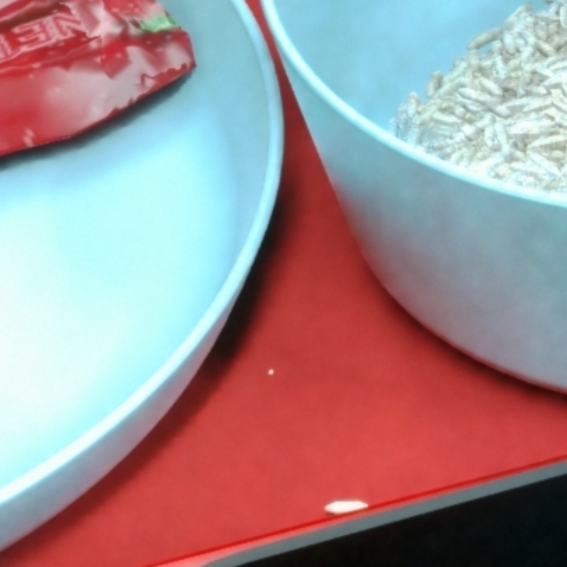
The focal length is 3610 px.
Distance of the surface at 418,449 relative to the surface at 190,213? Tell me briefly. Answer: About 5.8 cm.
Distance of the surface at 130,421 relative to the surface at 507,146? Tell me briefly. Answer: About 8.4 cm.
Distance of the surface at 435,261 relative to the surface at 460,120? Tell me briefly. Answer: About 5.9 cm.
At what distance from the camera does the surface at 190,213 appear? Answer in a sentence. Answer: Its depth is about 52.9 cm.
How much distance separates the camera from the surface at 130,421? Tell me briefly. Answer: About 47.0 cm.
How far off is the surface at 418,449 from whoever took this picture? Tell me briefly. Answer: About 49.3 cm.
Let me know the depth of the surface at 507,146. Tell me briefly. Answer: Approximately 52.3 cm.
